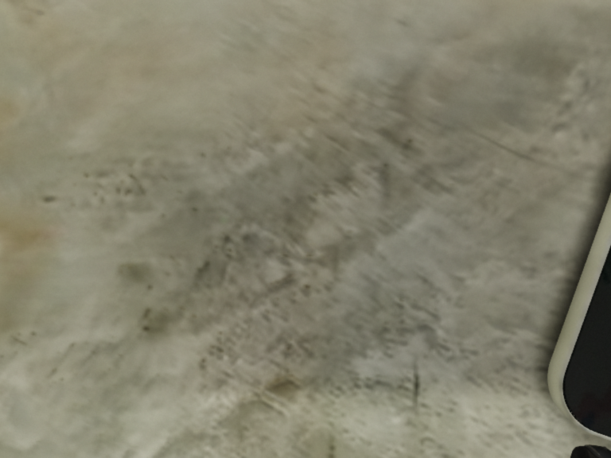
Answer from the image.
Estimate depth: point (236, 319). Use mm. Leave out the unit.
=> 144
Need depth of point (575, 366) from the camera. Use mm. Leave out the unit.
=> 136
Measure point (517, 437) to point (575, 366), straight line. Use mm. Leave out the unit.
=> 23
Depth reading at point (413, 79)? Use mm. Leave out the unit.
=> 144
Judging from the image, how far is point (388, 298) from point (236, 319)? Use mm. Leave out the unit.
=> 37
How far off is point (133, 428) from whoever took this picture? Use mm. Leave out the unit.
=> 143
Work out how far point (453, 32) is from point (413, 79). Use mm. Leave out the unit.
=> 15
